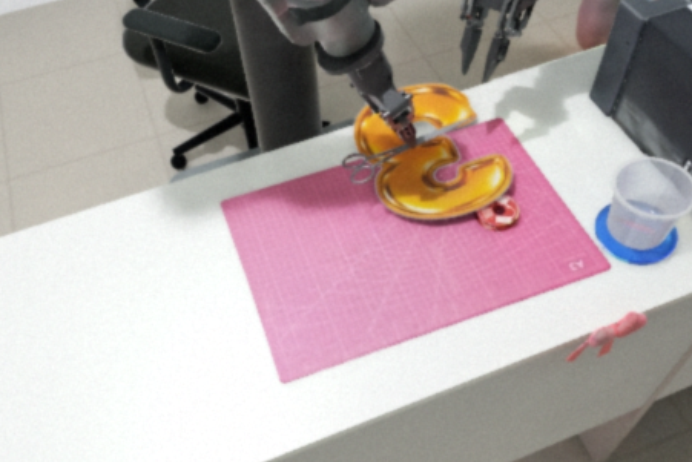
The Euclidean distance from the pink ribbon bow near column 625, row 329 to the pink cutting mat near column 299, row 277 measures 40.8 cm.
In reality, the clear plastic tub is 11.9 cm wide.
